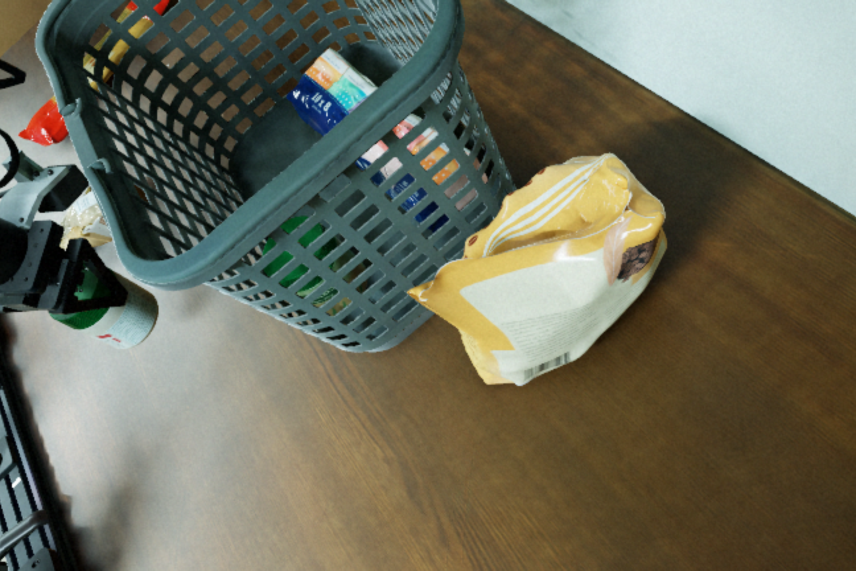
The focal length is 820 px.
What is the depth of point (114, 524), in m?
0.84
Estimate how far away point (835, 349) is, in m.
0.61
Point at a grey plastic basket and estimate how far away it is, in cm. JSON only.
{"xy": [291, 160], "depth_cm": 92.9}
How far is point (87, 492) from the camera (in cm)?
87.5
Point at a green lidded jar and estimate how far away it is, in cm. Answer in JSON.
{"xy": [131, 327], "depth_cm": 81.7}
